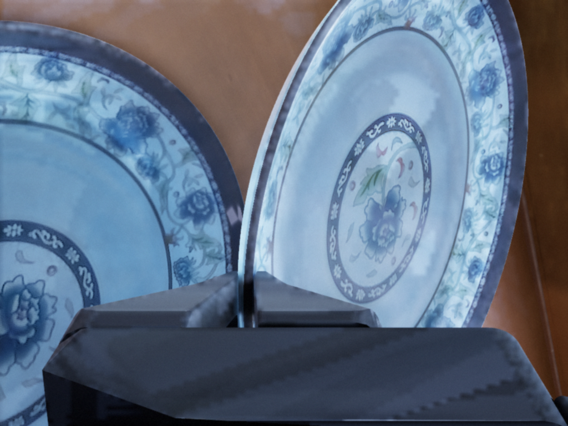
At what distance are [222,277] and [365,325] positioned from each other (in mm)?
63

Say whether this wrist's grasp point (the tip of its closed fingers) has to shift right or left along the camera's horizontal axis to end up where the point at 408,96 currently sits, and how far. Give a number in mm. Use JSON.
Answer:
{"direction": "right", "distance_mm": 53}

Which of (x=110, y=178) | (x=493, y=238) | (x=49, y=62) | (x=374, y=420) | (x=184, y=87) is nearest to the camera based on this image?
(x=374, y=420)

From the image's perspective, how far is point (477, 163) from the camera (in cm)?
28.2

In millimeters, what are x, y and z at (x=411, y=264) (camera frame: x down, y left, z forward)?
(20, -51, 262)

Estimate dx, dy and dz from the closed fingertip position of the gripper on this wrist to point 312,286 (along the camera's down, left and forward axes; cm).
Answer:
(0.1, -1.8, 2.9)

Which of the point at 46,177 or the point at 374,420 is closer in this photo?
the point at 374,420

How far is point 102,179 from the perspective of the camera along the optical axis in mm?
208

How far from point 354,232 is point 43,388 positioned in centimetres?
11.2

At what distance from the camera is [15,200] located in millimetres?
188

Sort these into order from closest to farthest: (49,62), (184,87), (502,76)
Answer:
1. (49,62)
2. (184,87)
3. (502,76)

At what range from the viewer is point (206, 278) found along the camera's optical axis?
24.3 centimetres

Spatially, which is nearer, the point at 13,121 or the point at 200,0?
the point at 13,121

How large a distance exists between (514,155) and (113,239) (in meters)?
0.174

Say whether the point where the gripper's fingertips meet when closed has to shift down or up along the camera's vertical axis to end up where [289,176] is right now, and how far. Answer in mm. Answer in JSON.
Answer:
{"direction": "up", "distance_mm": 32}

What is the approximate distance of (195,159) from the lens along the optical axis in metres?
0.221

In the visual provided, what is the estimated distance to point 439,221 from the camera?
0.273 metres

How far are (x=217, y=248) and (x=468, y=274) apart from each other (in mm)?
117

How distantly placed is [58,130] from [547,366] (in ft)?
1.886

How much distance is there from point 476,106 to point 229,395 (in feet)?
0.688

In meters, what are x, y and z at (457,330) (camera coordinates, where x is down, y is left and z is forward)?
(0.018, -0.026, 0.100)

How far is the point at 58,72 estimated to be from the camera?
18.0 cm

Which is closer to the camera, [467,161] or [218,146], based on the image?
[218,146]

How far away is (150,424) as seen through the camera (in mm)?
90

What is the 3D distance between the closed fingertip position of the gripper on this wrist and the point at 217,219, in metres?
0.059

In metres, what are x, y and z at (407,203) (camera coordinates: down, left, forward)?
(-0.004, -0.046, 0.249)

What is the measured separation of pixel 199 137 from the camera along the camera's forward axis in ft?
0.709
